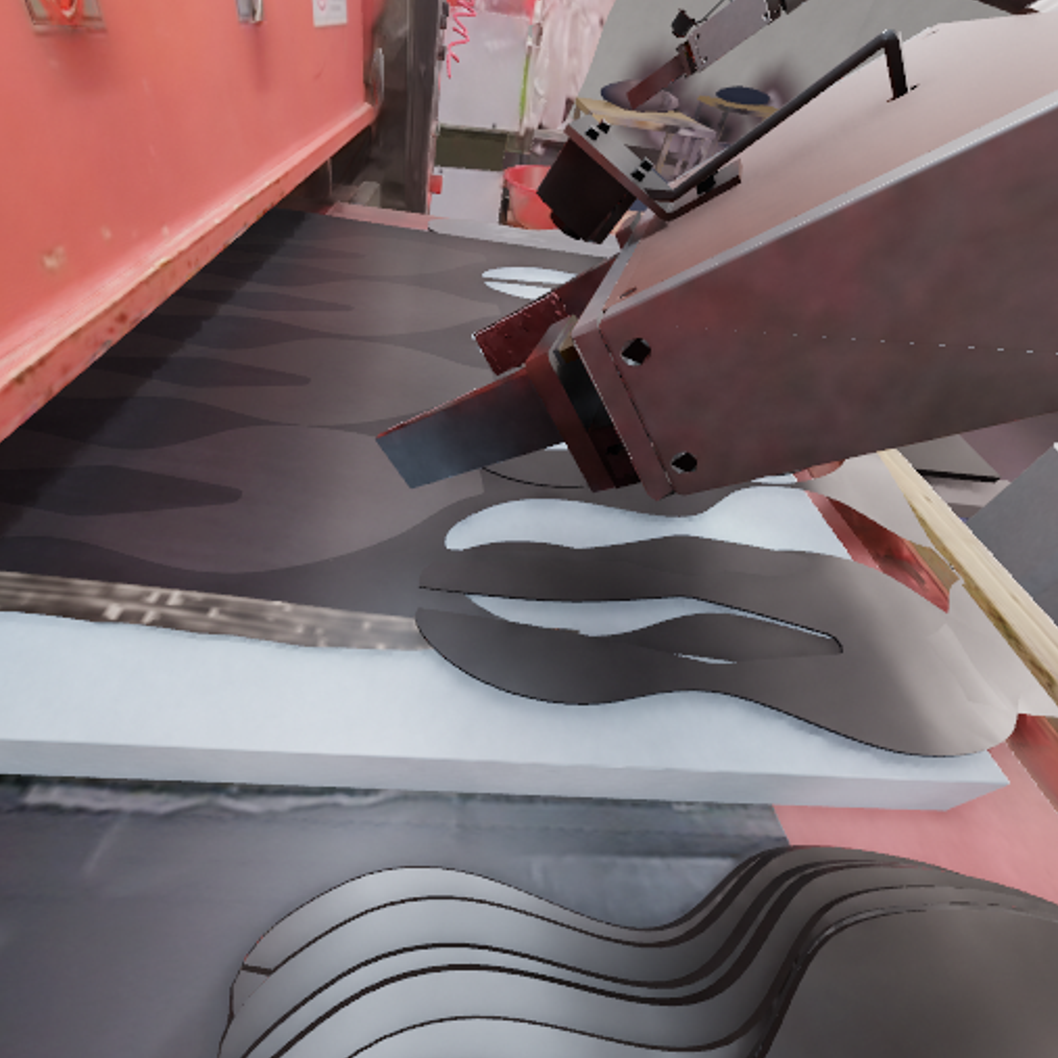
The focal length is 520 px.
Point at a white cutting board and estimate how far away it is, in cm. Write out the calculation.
Location: (353, 714)
Endpoints: (332, 786), (338, 647)
Span in pixels = sqrt((338 - 332)^2 + (786 - 647)^2) = 139 px
Actual span: about 5.6 cm
Distance = focal length * actual span / span in pixels = 520 * 5.6 / 139 = 20.9 cm
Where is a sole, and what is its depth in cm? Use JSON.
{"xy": [412, 996], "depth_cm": 15.8}
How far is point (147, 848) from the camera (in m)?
0.20
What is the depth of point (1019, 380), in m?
0.08
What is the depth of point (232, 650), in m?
0.22
